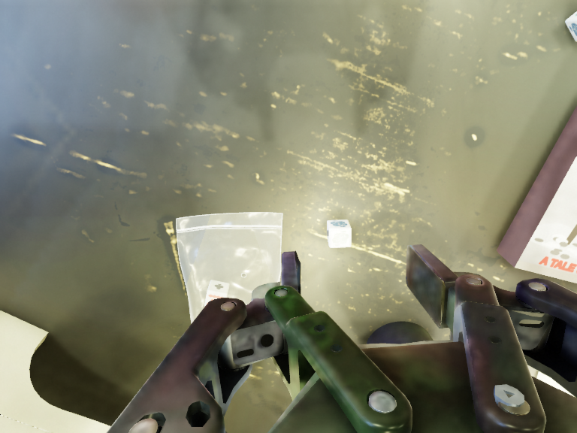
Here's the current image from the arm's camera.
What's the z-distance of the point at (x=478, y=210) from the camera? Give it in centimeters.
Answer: 25.7 cm
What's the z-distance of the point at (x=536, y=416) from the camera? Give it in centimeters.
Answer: 6.5 cm
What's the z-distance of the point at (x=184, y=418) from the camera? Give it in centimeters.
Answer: 7.3 cm
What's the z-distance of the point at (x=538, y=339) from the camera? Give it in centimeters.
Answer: 11.4 cm
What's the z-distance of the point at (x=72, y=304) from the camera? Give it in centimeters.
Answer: 28.9 cm
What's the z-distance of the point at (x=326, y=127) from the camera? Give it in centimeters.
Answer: 23.3 cm
